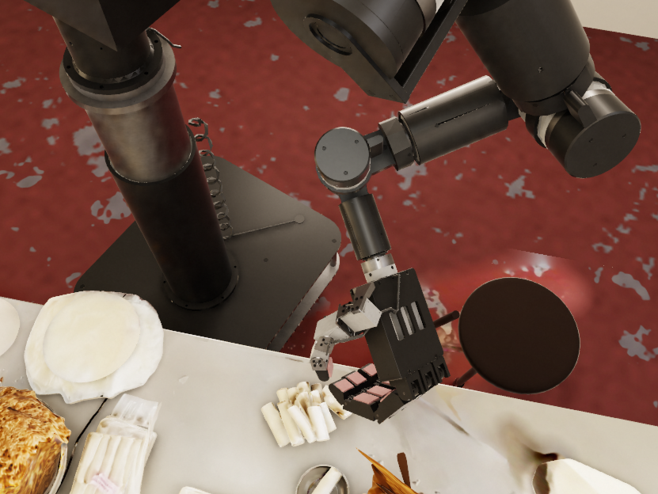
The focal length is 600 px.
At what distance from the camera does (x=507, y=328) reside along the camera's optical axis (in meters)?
1.461

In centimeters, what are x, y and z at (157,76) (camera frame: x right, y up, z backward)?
(-26.5, 26.4, -92.5)

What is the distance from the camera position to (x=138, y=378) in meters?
1.060

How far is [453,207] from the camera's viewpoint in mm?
2231

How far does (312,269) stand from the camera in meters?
1.651

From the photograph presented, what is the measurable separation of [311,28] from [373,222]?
36.2 cm

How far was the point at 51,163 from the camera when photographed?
7.507ft

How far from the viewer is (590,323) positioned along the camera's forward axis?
6.628ft

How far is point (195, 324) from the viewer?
157.1 centimetres

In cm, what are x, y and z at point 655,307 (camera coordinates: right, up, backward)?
(114.1, -21.1, -205.2)

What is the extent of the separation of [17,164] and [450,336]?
1.722m

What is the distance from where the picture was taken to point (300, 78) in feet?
8.259

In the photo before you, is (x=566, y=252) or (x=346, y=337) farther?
(x=566, y=252)

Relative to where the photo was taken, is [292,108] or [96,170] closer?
[96,170]

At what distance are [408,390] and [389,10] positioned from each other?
1.632 ft

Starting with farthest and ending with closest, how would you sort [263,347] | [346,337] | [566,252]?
1. [566,252]
2. [263,347]
3. [346,337]

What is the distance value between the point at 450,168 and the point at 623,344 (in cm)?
88.6

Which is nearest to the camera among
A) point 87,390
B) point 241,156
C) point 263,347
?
point 87,390

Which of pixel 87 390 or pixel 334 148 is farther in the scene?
pixel 87 390

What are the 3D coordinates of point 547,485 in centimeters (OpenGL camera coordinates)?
(36.0, -39.2, -97.8)

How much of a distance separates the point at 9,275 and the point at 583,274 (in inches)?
78.70

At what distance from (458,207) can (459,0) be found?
1748 mm

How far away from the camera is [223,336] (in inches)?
61.26
